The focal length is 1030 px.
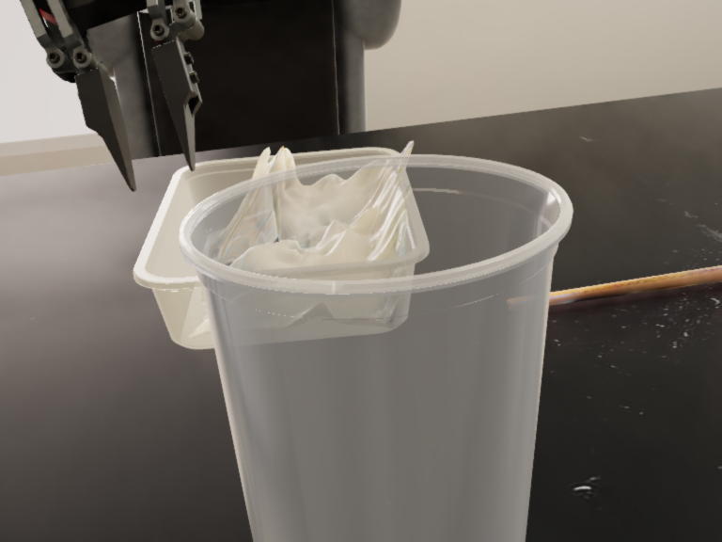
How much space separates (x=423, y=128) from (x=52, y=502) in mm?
464

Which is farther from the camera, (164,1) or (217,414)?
(164,1)

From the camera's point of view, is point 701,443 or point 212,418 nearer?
point 701,443

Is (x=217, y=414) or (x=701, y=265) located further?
(x=701, y=265)

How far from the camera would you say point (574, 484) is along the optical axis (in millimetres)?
314

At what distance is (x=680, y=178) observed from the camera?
0.583 m

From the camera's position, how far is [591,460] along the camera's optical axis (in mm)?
325

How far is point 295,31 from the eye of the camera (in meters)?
0.826

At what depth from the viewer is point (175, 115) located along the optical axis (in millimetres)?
477

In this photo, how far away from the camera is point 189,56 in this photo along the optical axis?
48.6cm

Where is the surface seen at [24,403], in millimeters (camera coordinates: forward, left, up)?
(390, 128, -50)

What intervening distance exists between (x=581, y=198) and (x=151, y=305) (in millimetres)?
243

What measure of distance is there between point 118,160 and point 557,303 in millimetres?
212

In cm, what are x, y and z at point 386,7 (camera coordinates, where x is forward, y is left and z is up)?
(83.0, -2.1, 21.3)

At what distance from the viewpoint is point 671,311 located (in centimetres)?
42.1

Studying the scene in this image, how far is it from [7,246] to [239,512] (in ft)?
1.005

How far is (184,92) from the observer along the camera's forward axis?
47.6cm
